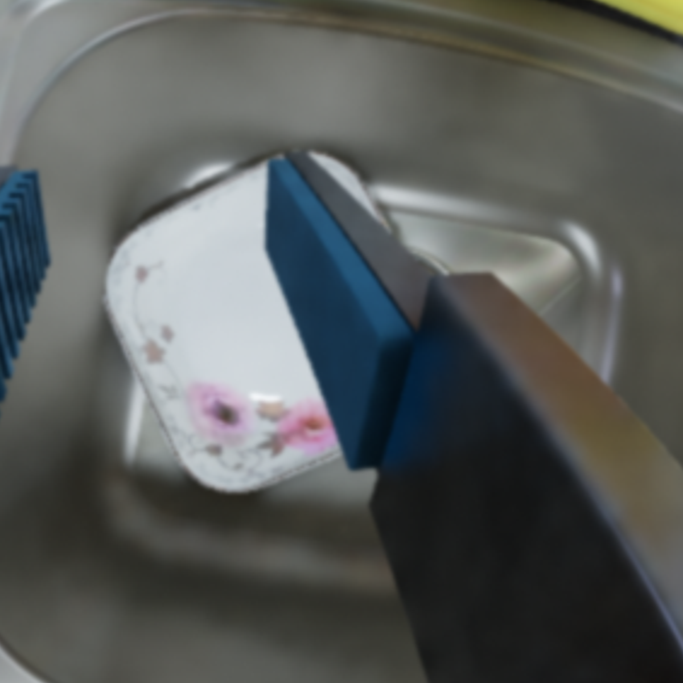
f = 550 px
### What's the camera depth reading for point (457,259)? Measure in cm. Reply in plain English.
37.7 cm from the camera.

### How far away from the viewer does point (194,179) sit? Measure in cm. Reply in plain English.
Depth: 34.6 cm.

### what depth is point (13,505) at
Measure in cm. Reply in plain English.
That's 23.6 cm.

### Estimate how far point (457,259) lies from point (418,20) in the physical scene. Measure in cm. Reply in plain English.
Estimated: 20.3 cm.

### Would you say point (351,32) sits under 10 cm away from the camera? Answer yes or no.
No

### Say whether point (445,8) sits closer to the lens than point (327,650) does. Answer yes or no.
Yes

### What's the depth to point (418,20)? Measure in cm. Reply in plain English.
The camera is 19.1 cm from point (418,20).

